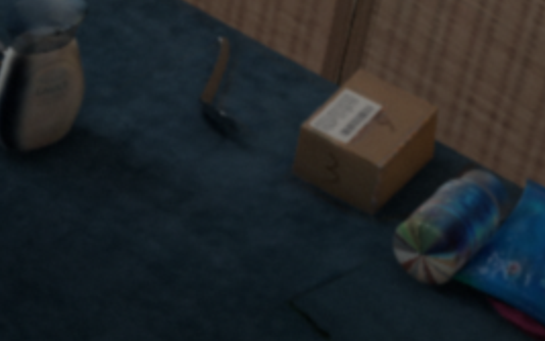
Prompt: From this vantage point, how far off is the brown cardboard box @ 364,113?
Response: 5.6ft

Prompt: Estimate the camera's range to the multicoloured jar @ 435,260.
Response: 5.3ft

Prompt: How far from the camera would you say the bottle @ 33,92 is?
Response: 5.4ft

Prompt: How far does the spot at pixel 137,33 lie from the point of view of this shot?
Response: 6.1ft

